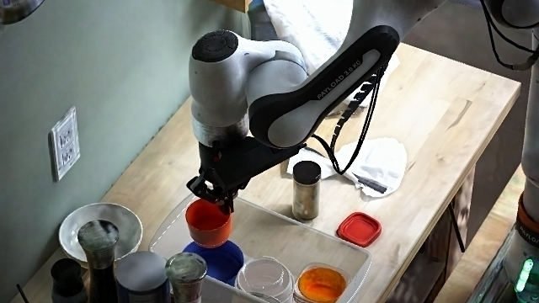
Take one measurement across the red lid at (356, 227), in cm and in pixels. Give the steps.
Real size ≈ 6.7 cm
Endpoints: (343, 221), (377, 238)
Size in the image = √((377 − 343)² + (238 − 221)²) = 38 px
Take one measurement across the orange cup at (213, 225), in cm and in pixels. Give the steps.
Real size ≈ 7.7 cm
Endpoints: (185, 217), (230, 231)
Size in the image = √((230 − 185)² + (231 − 217)²) = 47 px
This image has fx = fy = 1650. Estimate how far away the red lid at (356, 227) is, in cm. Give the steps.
Distance = focal length × real size ÷ size in the image = 1650 × 6.7 ÷ 38 = 290.9 cm
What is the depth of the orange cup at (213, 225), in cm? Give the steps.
Distance = focal length × real size ÷ size in the image = 1650 × 7.7 ÷ 47 = 270.3 cm
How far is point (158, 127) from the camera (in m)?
3.07
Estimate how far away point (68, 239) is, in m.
2.82
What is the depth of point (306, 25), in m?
3.08
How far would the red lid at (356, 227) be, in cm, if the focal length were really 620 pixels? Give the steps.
Distance = focal length × real size ÷ size in the image = 620 × 6.7 ÷ 38 = 109.3 cm
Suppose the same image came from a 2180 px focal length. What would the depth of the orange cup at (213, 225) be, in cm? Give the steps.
Distance = focal length × real size ÷ size in the image = 2180 × 7.7 ÷ 47 = 357.1 cm
